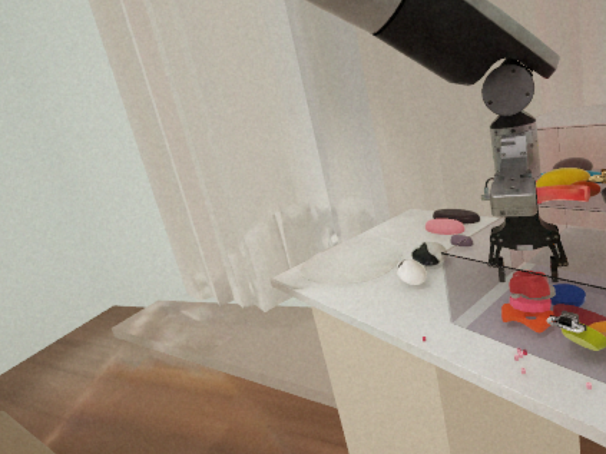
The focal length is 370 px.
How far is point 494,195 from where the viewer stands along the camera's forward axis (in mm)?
329

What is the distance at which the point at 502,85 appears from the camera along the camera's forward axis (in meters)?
0.381

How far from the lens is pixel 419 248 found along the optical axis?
70.2 cm

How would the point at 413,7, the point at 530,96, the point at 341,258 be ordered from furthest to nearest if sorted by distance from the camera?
1. the point at 341,258
2. the point at 530,96
3. the point at 413,7

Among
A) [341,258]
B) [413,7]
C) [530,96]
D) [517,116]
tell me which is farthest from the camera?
[341,258]

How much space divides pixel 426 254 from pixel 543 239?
0.838 ft

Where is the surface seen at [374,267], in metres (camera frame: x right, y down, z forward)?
(0.150, 0.082, 0.770)

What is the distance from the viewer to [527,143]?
0.406 metres

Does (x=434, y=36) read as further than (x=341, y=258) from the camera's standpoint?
No

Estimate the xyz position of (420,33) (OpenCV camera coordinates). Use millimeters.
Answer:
(115, -193, 341)

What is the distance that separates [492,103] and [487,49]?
0.220 feet

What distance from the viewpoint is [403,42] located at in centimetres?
35.5

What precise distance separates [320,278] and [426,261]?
223 mm

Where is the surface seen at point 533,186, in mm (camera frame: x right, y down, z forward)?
(219, -38, 320)

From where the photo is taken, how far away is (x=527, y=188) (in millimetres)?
321

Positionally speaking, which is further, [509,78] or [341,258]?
[341,258]

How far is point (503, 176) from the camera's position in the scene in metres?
0.354

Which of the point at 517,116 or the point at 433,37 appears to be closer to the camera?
the point at 433,37

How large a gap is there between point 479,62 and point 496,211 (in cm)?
16.4

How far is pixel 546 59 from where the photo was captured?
0.360 meters

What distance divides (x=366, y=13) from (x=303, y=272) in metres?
0.593

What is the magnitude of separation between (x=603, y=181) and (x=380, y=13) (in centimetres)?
34.2

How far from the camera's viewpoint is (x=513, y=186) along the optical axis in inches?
12.85
